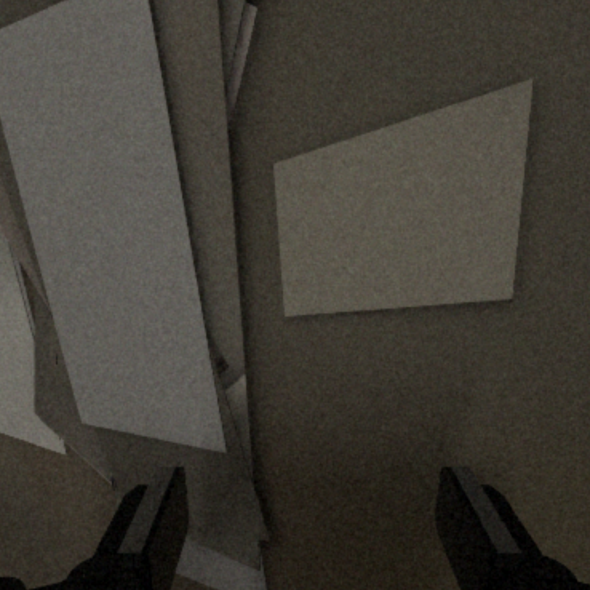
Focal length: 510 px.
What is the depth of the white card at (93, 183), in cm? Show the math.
Real span ≈ 22.8 cm
Endpoints: (61, 1), (137, 434)
Apparent span = √((137 − 61)² + (434 − 1)²) = 440 px
Distance from the camera = focal length × real span ÷ apparent span = 510 × 22.8 ÷ 440 = 26.4 cm
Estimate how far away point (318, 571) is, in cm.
28.5
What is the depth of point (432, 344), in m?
0.207
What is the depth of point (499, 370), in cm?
19.5
